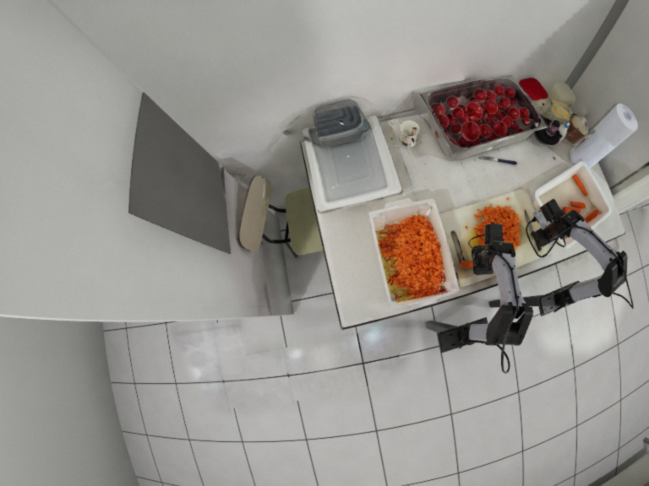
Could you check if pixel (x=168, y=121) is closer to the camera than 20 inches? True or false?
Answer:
False.
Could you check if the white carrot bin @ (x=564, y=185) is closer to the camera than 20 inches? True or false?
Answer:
False.
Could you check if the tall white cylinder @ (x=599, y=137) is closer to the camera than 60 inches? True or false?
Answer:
True.
